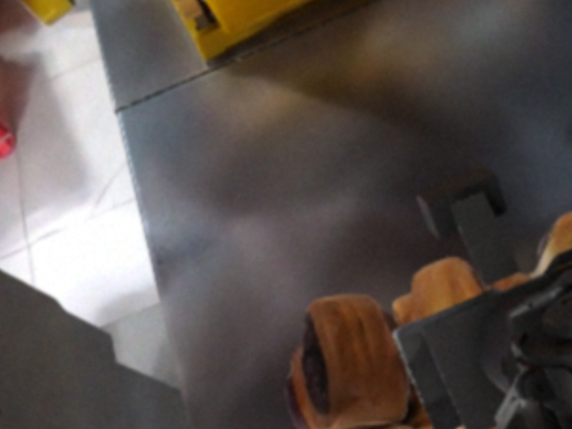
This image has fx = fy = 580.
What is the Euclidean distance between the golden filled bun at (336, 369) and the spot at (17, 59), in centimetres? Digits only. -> 191.0
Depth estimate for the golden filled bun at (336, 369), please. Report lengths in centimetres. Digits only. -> 48.8
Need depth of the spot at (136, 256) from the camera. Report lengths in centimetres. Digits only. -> 153.9
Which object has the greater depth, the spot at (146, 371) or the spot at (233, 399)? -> spot at (146, 371)
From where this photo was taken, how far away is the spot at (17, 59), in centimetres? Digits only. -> 200.5
